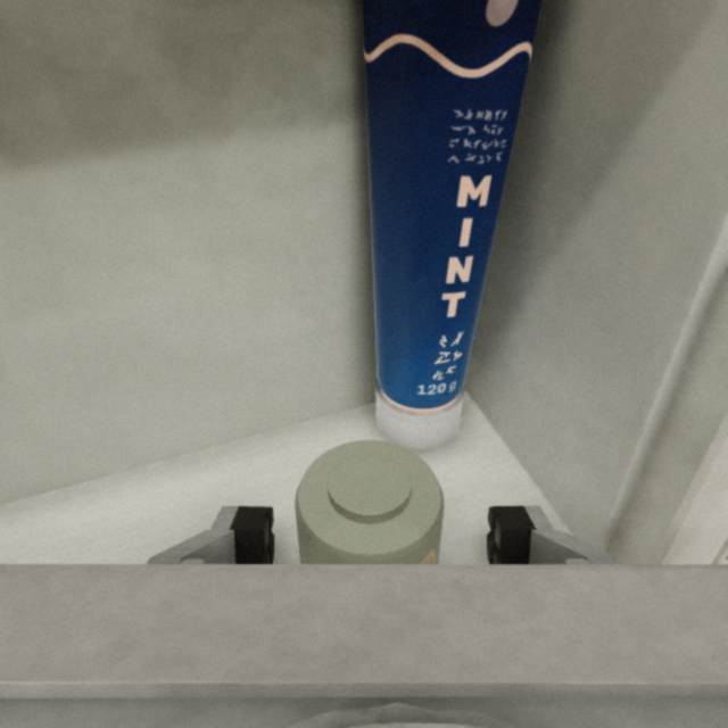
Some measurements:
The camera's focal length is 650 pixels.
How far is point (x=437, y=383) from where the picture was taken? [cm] 23cm
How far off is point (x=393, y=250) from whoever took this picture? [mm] 203mm
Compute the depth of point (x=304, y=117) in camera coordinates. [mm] 187mm
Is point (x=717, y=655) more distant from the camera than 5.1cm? yes
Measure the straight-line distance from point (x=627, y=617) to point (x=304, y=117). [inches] 6in
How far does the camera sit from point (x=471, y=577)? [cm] 14cm
